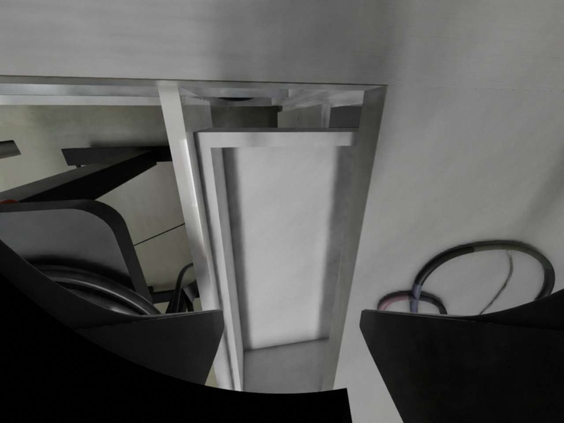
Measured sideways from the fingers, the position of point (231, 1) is 3.8 cm left.
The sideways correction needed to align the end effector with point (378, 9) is 6.4 cm right.
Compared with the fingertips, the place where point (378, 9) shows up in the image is higher.
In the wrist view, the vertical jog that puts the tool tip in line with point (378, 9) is 17.9 cm up.
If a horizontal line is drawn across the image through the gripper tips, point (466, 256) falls above it.
